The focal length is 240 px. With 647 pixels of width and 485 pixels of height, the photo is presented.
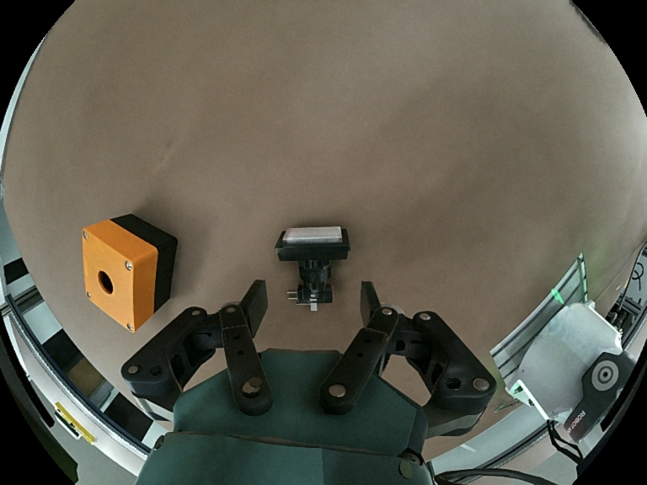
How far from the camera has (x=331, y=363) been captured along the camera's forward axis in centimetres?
8.1

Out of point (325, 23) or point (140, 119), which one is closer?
point (325, 23)

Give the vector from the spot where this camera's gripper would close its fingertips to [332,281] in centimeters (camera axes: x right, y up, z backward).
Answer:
(1.3, 0.1, -4.0)

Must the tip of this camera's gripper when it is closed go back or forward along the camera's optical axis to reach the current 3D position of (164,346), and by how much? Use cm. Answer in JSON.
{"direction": "back", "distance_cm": 8.5}

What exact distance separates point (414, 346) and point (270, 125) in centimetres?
17.7

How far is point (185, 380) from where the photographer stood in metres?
0.087

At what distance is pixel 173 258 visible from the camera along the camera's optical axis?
7.69 inches

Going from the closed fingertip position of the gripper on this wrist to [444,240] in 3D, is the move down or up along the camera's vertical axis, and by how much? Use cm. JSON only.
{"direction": "up", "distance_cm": 3.6}

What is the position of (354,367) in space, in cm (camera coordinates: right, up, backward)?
(1.0, -4.1, -7.0)

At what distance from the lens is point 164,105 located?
160 millimetres

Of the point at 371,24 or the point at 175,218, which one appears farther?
the point at 175,218

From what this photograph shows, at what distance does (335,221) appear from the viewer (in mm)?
188

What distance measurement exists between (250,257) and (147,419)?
1.553 metres

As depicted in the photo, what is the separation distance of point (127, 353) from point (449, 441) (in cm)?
58.2

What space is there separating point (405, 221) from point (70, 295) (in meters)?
0.500

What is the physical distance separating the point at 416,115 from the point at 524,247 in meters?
0.176

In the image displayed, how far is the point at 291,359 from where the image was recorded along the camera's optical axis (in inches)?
3.24

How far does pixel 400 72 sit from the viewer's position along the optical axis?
0.151m

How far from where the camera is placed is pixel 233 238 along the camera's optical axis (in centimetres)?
19.4

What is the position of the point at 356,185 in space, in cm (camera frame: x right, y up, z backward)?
(2.6, 4.4, -17.9)

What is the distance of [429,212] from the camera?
0.183 meters

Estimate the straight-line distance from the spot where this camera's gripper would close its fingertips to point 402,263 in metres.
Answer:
0.082

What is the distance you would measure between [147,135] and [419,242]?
27.0 centimetres

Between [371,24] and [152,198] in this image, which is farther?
[152,198]

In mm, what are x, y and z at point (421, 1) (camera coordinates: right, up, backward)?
(90, 222, -125)
